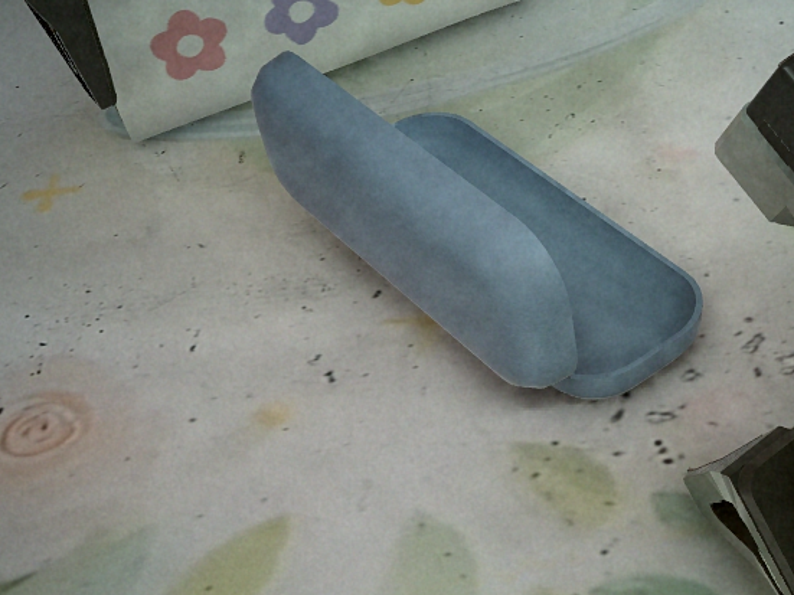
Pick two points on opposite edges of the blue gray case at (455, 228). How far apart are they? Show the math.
Physical span ≈ 16.5 cm
Opposite edges: (252, 85), (658, 370)
Apparent span = √((658 − 252)² + (370 − 85)²) = 496 px
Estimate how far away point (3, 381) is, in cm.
53.4
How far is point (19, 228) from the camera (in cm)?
59.3
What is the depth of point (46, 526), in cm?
48.4
